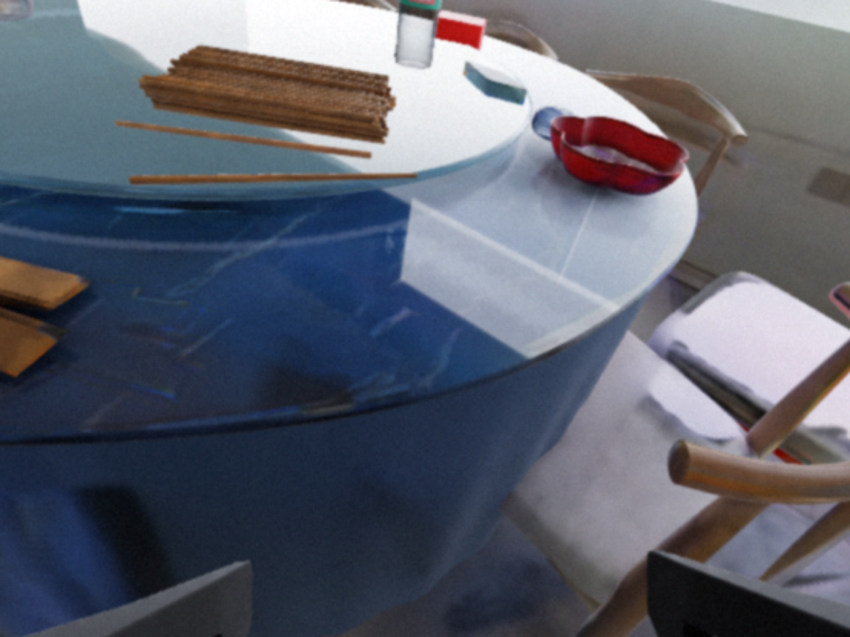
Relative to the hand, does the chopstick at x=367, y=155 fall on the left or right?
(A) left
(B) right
(A)
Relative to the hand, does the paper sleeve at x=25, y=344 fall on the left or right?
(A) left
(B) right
(A)
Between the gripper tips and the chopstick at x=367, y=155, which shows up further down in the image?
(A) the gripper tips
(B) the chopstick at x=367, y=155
(A)
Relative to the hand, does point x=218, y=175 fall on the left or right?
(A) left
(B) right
(A)
